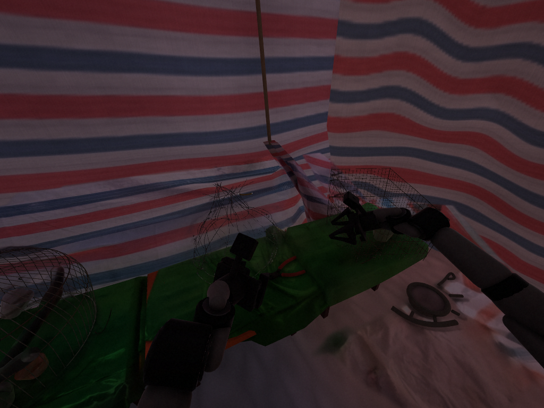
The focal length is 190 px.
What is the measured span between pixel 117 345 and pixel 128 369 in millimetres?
112

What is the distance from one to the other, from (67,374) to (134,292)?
11.72 inches

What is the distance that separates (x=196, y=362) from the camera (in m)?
0.205

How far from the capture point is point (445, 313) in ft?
3.347

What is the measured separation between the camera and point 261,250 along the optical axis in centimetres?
101.9

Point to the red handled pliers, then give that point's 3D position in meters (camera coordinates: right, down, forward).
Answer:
[275, 276], at (0.016, 0.328, 0.861)

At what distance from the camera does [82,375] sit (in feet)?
2.056

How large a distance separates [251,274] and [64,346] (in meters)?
0.724

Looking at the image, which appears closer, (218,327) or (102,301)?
(218,327)

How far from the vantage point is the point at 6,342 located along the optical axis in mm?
717

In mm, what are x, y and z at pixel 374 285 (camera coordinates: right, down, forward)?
(456, 362, 849)

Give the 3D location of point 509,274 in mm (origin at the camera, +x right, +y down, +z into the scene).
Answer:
(438, 131, 350)

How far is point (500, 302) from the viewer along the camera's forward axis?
0.348 metres

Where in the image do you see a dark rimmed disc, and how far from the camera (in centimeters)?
(425, 295), 112.6 centimeters

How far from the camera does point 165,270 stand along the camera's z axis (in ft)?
3.033

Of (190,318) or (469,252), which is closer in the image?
(469,252)

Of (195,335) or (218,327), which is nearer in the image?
(195,335)

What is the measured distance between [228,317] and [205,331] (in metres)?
0.045

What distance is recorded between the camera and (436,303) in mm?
1080
